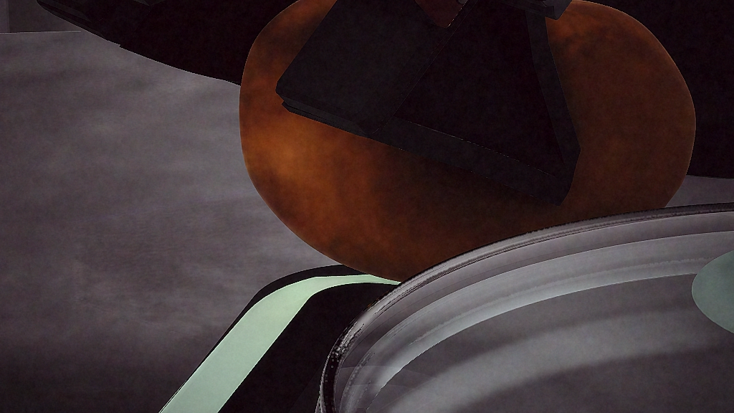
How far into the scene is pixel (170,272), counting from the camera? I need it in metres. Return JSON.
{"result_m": 0.854}
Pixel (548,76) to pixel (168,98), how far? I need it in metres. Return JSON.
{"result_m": 0.524}
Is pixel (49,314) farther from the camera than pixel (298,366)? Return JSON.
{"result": true}
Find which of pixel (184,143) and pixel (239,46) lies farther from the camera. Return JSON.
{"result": "pixel (184,143)"}
